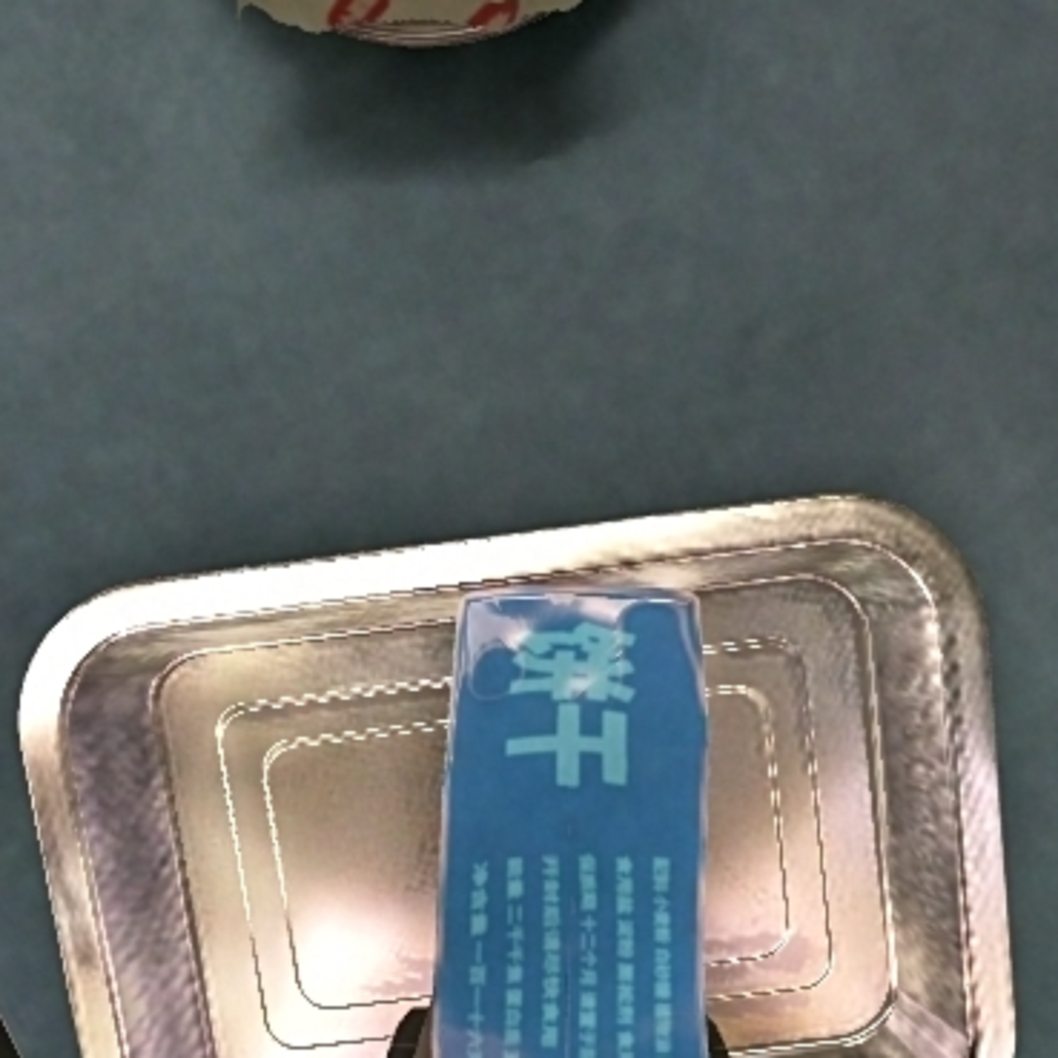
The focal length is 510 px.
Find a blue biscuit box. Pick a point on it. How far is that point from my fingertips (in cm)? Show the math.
Where the fingertips would meet: at (556, 1032), depth ≈ 12.0 cm
Blue biscuit box: at (531, 973), depth ≈ 9.1 cm
Forward = object depth − fingertip depth = 9.1 − 12.0 = -2.9 cm
Right of the fingertips ≈ -0.5 cm
Down from the fingertips ≈ -3.5 cm
Straight-line distance = √(forward² + right² + down²) = √((-2.9)² + (-0.5)² + (-3.5)²) = 4.6 cm
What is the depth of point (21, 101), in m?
0.140
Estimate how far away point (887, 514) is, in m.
0.127
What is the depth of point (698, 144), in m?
0.141
